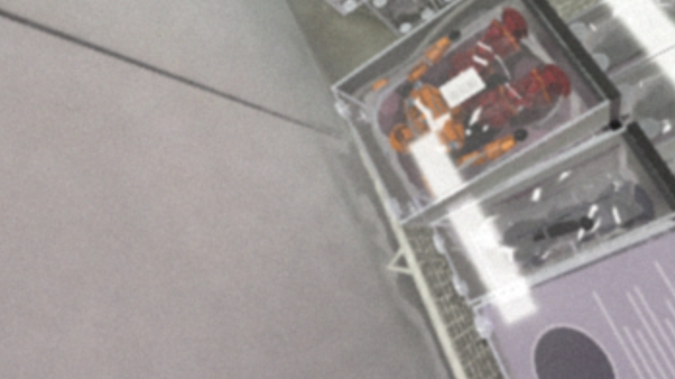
Let me know the depth of the case at (563, 205). Answer in inches. Answer in a sentence.
The depth of the case at (563, 205) is 10.1 inches.
I want to know how far the case at (563, 205) is from the surface at (196, 213). Answer in inches. Answer in a sentence.
In the real scene, the case at (563, 205) and the surface at (196, 213) are separated by 6.9 inches, point to point.
Compute the depth of the surface at (269, 372) in camera coordinates. Answer in inches. Answer in a sentence.
The distance between the lens and the surface at (269, 372) is 7.3 inches.
The surface at (331, 285) is how far from the surface at (269, 372)? Answer in inches. Answer in a sentence.
The surface at (269, 372) and the surface at (331, 285) are 2.8 inches apart.
Okay, the surface at (383, 267) versus the surface at (231, 350): which one's closer to the camera? Answer in a sentence.
When the surface at (383, 267) and the surface at (231, 350) are compared by distance to the camera, the closer is the surface at (231, 350).
Let me know the depth of the surface at (196, 213). Answer in inches. Answer in a sentence.
The distance from the camera to the surface at (196, 213) is 7.5 inches.
I'd like the distance from the camera to the surface at (47, 53). Answer in inches. Answer in a sentence.
The surface at (47, 53) sits 6.5 inches from the camera.
